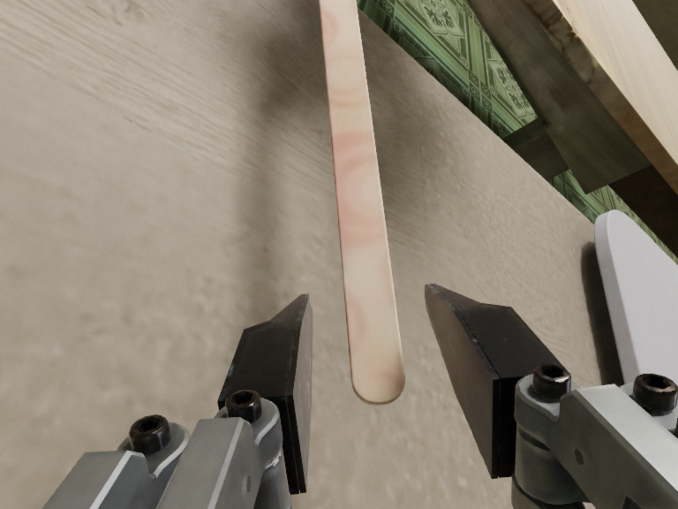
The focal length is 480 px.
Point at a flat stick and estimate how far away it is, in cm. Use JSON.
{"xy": [369, 332], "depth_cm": 13.0}
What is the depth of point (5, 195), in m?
0.126
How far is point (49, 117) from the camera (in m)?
0.142
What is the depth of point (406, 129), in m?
0.277
